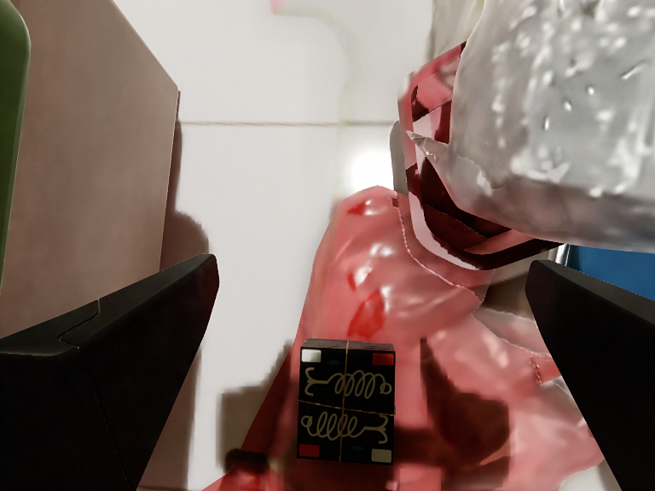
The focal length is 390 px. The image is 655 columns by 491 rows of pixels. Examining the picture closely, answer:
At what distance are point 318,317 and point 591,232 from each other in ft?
0.619

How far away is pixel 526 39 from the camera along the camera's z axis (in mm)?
153

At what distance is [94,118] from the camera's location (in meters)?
0.222

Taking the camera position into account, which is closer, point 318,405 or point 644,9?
point 644,9

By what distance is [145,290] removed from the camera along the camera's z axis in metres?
0.082

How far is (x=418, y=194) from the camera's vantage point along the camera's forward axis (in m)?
0.256

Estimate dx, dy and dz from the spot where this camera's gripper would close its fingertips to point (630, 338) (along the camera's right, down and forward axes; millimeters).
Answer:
(44, 9, -38)

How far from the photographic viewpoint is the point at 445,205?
1.024 feet

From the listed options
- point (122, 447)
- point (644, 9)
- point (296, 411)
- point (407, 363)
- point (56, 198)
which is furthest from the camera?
point (296, 411)

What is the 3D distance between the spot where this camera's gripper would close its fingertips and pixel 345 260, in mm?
174

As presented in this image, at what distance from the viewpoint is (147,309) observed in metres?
0.077

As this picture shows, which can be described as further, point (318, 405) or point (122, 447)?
point (318, 405)

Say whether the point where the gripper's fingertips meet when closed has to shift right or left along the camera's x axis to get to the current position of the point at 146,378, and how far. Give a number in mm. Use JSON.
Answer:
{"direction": "left", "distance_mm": 48}

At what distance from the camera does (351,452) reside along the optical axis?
0.240 metres

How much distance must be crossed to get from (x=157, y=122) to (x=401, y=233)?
0.202 meters

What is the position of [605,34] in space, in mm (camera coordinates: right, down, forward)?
(100, -76, 141)

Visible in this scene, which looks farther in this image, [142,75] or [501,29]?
[142,75]

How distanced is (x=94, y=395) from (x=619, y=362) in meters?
0.095

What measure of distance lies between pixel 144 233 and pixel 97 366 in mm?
252

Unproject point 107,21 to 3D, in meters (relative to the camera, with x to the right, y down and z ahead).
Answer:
(-0.127, -0.129, 0.227)

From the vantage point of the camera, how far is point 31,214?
18.2 centimetres

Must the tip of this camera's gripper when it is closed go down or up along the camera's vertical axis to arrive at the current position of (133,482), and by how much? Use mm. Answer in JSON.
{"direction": "down", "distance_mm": 38}

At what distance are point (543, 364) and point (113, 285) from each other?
29.9cm

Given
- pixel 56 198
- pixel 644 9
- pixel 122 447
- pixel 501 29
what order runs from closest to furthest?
1. pixel 122 447
2. pixel 644 9
3. pixel 501 29
4. pixel 56 198

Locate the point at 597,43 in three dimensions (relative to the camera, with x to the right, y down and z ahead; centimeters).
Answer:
(9.6, -7.2, 14.0)

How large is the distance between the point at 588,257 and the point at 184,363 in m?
0.295

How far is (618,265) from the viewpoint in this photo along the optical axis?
0.928ft
